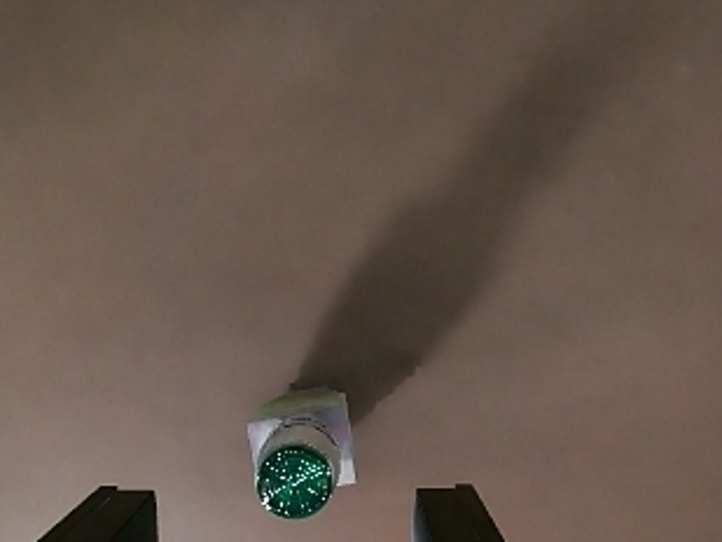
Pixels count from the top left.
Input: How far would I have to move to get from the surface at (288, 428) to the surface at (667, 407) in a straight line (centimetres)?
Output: 17.7
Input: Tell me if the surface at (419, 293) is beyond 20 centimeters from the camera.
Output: yes
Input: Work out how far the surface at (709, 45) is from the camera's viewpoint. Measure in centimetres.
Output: 26.2
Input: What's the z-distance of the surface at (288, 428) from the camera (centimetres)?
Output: 18.9
